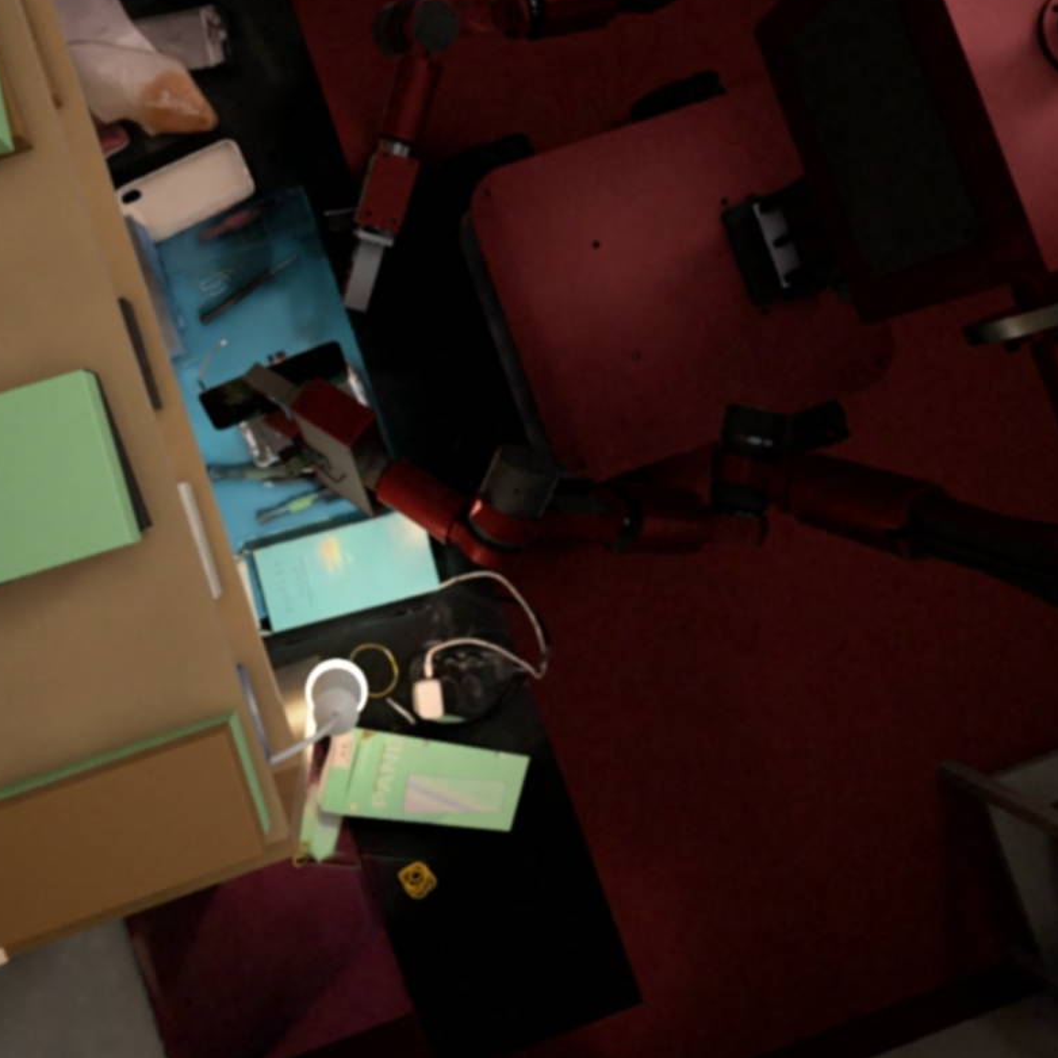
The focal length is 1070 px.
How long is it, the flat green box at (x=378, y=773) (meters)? 0.23 m or so.
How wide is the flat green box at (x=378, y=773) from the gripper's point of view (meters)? 0.09 m or so.
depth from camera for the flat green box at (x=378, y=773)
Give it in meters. Looks like 1.23 m.
